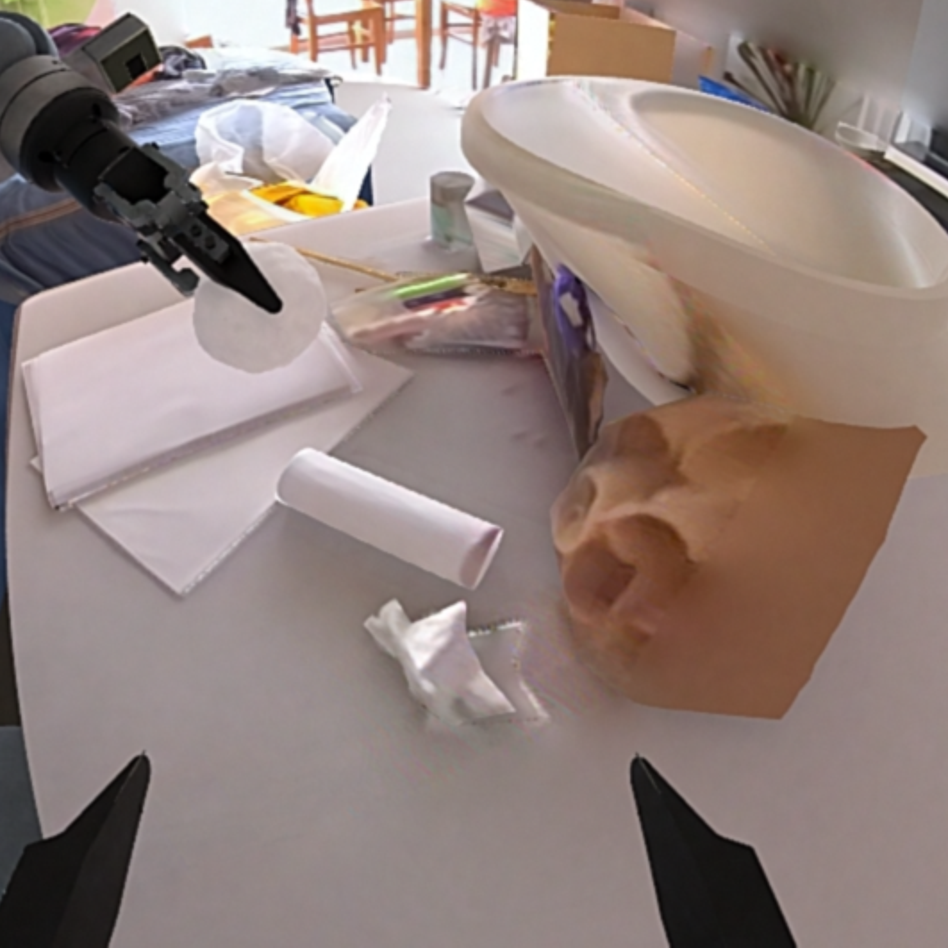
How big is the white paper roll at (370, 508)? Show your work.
Actual size ≈ 13.5 cm
Edges: (282, 471), (490, 560)
Apparent size = √((490 − 282)² + (560 − 471)²) = 226 px
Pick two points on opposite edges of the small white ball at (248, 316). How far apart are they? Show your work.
Actual size ≈ 6.8 cm
Edges: (203, 350), (314, 268)
Apparent size = √((314 − 203)² + (350 − 268)²) = 138 px
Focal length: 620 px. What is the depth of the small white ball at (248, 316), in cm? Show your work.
Distance from the camera = focal length × actual size / apparent size = 620 × 6.8 / 138 = 30.6 cm
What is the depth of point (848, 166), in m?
0.383
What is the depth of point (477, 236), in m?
0.563
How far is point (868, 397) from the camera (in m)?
0.268
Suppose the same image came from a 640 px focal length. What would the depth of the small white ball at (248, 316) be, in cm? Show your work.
Distance from the camera = focal length × actual size / apparent size = 640 × 6.8 / 138 = 31.5 cm
